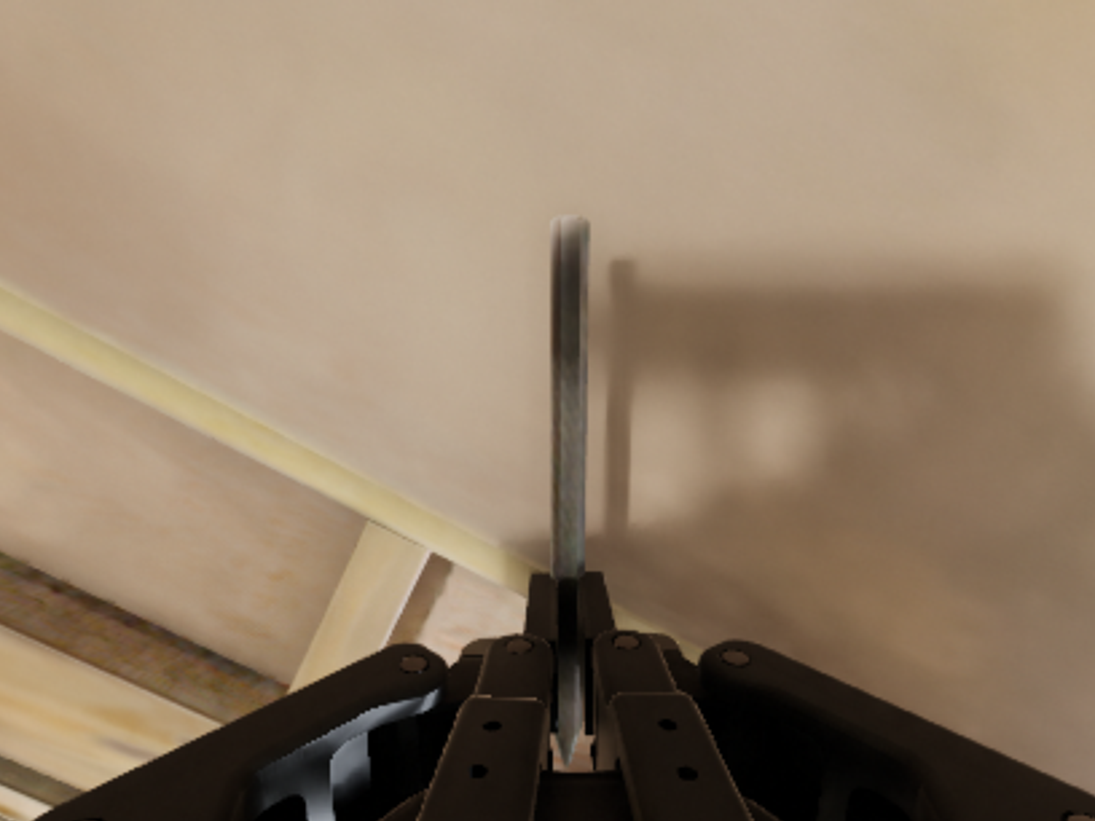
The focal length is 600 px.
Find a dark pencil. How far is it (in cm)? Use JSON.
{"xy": [575, 323], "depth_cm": 13.1}
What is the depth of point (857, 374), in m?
0.18
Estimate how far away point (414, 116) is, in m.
0.17
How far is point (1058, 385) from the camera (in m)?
0.18
